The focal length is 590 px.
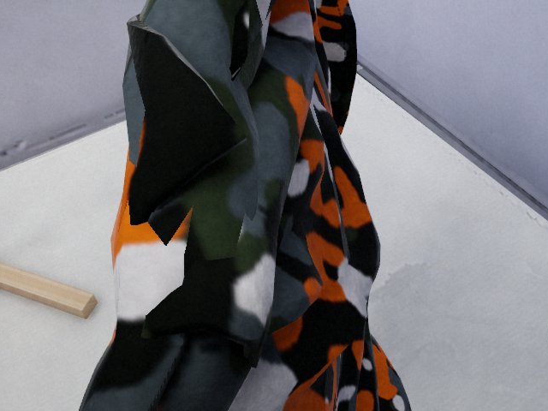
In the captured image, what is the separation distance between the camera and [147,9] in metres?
0.092

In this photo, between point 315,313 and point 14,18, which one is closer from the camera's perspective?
point 315,313

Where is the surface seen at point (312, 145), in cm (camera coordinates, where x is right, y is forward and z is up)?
(0.8, 12.9, 1.3)

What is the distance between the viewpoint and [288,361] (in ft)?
0.394

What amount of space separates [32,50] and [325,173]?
1.950 feet

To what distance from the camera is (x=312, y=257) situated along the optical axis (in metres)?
0.136

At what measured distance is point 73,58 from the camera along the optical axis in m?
0.679

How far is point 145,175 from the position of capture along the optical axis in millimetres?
78

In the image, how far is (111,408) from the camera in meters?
0.071

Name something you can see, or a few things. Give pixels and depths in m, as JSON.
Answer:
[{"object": "wooden clothes rack", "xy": [24, 284], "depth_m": 0.564}]

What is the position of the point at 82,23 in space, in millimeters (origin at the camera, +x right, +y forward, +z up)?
(-213, 659, 203)

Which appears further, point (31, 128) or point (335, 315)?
point (31, 128)

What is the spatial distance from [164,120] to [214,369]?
0.034 metres

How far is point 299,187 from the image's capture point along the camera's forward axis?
0.396 ft

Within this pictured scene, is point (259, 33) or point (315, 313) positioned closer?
point (259, 33)

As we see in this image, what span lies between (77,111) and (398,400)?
53.7cm

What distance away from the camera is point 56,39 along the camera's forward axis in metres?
0.655

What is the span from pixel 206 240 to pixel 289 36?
0.214ft
